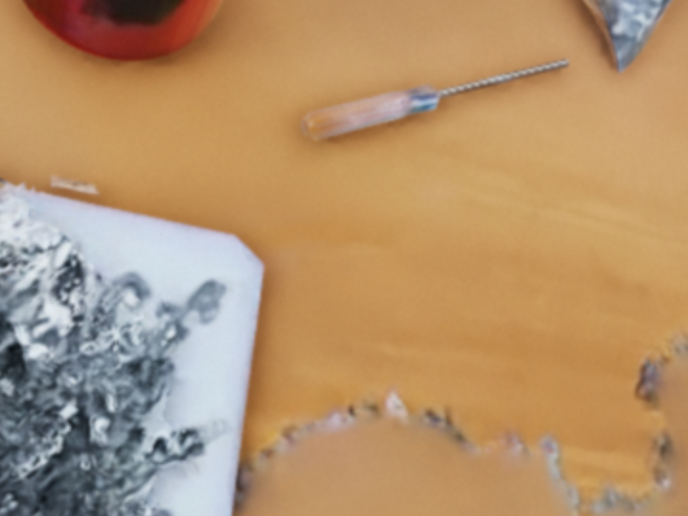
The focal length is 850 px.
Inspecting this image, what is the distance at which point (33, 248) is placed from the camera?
0.768 feet

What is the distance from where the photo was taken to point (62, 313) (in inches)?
9.05

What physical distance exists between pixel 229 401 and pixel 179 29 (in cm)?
11.8

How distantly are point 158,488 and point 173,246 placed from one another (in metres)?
0.072

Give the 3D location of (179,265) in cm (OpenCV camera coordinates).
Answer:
(-5.2, 0.2, 26.3)

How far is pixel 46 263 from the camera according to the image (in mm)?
236

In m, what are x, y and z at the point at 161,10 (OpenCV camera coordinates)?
(-0.054, -0.074, 0.249)

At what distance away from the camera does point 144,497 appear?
0.788ft

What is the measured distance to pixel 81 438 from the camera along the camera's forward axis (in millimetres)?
228

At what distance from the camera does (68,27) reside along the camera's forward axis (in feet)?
0.848

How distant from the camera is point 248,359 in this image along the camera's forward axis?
0.868ft

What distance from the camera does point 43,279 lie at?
0.756ft

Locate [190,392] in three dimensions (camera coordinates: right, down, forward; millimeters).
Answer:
(-46, 40, 255)

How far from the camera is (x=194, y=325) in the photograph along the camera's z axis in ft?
0.853

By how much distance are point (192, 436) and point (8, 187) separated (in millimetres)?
91
